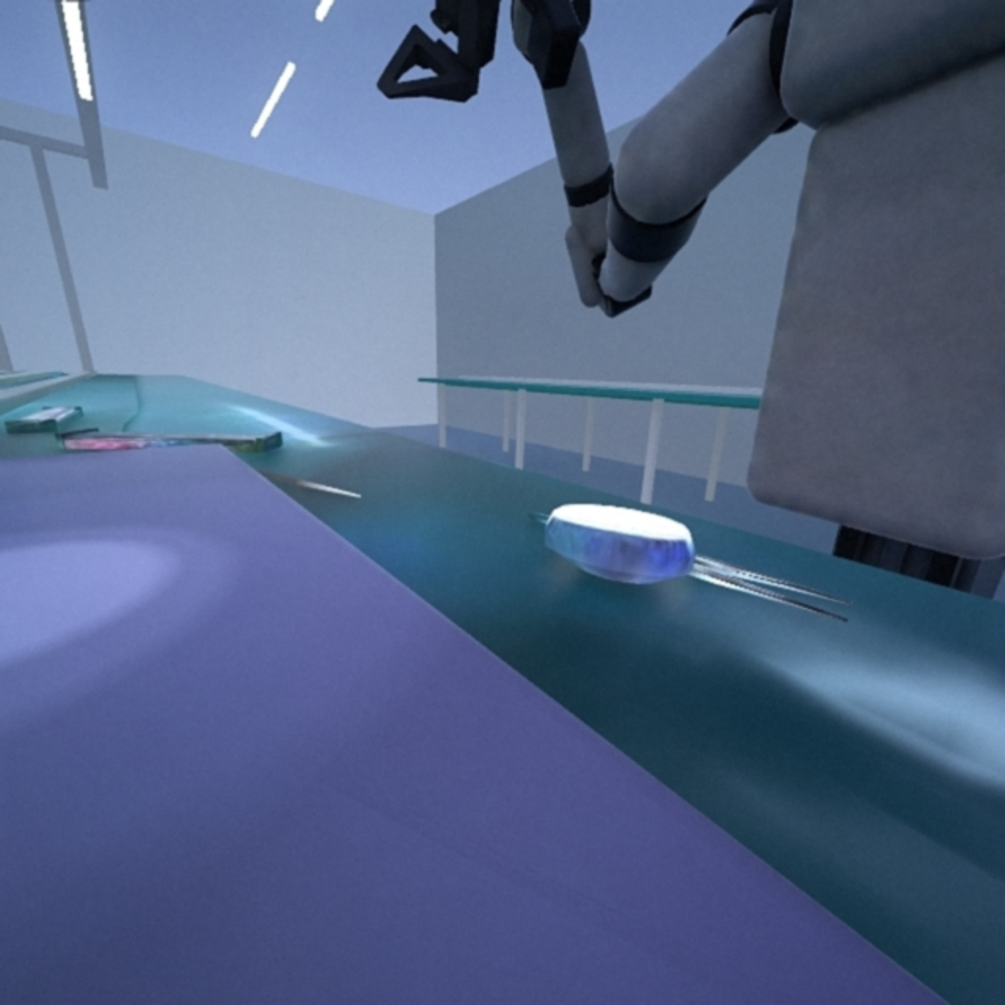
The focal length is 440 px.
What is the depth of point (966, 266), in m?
0.252
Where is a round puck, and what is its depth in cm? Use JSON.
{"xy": [654, 550], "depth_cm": 16.0}
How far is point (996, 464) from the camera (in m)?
0.252
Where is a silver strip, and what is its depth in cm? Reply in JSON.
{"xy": [65, 418], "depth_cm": 54.0}
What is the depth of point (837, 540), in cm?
42.8
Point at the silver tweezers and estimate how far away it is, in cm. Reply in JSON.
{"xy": [712, 572], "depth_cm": 17.2}
